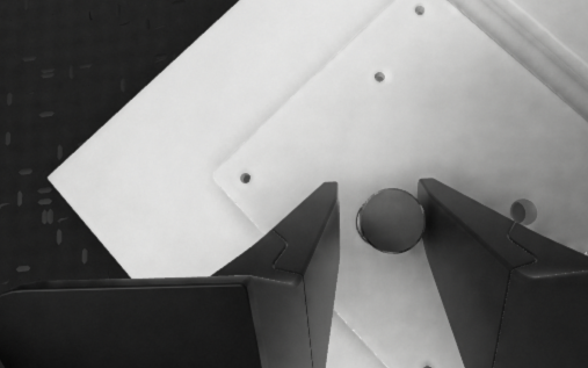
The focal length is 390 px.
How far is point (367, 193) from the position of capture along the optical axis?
136 millimetres

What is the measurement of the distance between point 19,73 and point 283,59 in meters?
0.12

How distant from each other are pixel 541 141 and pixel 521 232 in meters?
0.08

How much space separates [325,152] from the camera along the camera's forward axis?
0.459 feet

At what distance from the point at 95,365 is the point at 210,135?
0.12 metres

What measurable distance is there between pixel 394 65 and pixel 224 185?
3.00 inches

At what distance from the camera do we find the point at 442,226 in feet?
0.28

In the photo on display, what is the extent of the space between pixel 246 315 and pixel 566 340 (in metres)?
0.04

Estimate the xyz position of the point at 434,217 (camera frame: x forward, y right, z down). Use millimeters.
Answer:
(90, 34, 8)

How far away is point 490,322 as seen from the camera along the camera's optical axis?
0.07 metres

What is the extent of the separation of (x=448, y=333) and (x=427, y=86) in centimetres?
8.6

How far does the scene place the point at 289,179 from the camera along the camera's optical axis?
5.55 inches

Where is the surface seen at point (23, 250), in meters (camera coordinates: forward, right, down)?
(0.170, -0.107, 0.026)

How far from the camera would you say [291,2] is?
0.16 meters

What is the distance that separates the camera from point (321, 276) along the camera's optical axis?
0.256 ft

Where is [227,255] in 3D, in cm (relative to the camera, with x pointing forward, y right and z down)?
(15.0, -2.3, 2.6)

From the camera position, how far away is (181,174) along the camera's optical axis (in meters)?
0.16

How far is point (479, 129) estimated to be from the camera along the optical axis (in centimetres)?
13.2
